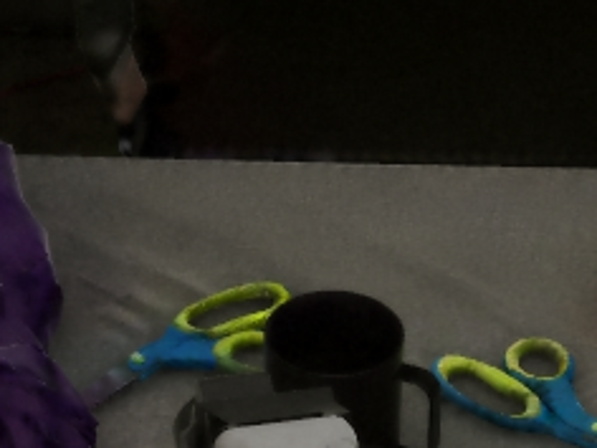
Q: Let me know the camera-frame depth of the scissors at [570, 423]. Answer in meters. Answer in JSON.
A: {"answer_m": 2.77}
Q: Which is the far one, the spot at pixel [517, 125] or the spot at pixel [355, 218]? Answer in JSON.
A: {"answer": "spot at pixel [517, 125]"}
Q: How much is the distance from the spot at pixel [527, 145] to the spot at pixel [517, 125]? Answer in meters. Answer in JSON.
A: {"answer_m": 0.03}
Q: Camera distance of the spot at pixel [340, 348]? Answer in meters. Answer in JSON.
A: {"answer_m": 2.74}
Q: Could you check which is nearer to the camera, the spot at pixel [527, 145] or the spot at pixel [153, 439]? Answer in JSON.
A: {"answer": "spot at pixel [153, 439]"}
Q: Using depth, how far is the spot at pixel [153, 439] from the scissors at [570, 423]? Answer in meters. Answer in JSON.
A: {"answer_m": 0.25}
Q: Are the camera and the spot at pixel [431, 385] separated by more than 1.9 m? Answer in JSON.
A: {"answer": true}
